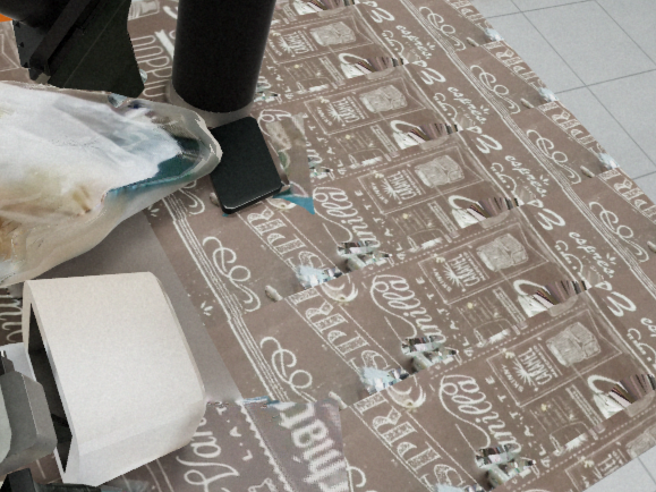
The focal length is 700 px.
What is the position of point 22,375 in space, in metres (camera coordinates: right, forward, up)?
(-0.155, 0.343, -0.065)

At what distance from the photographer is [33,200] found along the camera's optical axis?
570 mm

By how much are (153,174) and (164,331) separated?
18.3 cm

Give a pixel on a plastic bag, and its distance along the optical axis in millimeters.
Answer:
[96,166], 614 millimeters

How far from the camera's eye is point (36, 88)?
653 mm

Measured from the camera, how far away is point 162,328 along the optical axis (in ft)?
1.66

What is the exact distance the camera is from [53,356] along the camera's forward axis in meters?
0.45

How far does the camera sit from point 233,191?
702 mm

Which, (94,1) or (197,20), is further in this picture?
(197,20)

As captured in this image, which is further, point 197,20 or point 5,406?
point 197,20

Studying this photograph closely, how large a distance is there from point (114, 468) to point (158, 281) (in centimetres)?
14.1

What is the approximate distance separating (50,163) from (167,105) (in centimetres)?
13.1

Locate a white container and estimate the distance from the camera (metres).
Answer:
(120, 380), 0.466 metres

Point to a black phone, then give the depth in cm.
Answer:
[246,172], 72.0 cm

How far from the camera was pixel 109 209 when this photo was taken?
581mm

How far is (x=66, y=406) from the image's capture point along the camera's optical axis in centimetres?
44.4

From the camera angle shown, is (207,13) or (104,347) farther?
(207,13)

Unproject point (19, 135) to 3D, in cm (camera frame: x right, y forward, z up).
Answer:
(-26.3, 58.5, 9.4)

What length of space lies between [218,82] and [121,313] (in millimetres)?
296

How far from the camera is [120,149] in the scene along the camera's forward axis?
0.62 m
